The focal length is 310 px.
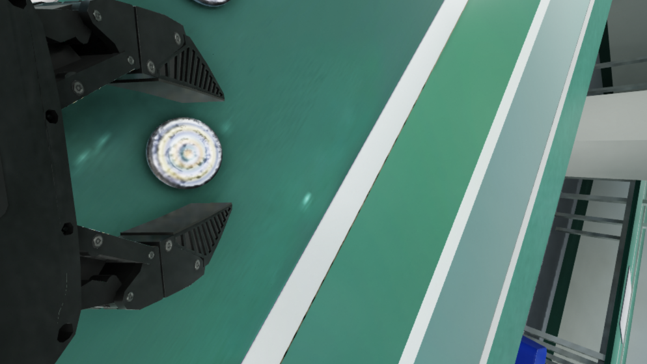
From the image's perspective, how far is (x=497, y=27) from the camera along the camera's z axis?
0.51 m

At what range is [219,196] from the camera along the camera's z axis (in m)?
0.23

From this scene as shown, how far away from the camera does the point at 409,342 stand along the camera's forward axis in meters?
0.41

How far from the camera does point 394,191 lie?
1.189 ft

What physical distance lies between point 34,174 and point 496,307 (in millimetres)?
715

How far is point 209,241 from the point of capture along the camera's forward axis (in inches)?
6.64

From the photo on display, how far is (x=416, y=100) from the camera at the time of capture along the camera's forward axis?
381 mm

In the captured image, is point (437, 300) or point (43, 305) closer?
point (43, 305)

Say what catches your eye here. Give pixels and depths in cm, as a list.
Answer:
- silver disc (193,148): 20.7 cm

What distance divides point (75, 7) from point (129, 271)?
88mm

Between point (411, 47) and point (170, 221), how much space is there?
1.076 feet

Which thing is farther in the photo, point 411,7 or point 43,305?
point 411,7

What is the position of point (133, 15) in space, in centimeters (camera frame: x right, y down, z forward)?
(-6.9, -6.0, 11.3)

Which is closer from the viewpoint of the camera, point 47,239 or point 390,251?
point 47,239

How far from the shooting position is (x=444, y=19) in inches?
16.01

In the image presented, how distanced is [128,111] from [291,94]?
0.12m

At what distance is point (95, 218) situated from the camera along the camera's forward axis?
0.596ft

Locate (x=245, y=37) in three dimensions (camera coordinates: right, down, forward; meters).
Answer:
(-0.059, -0.108, 0.232)
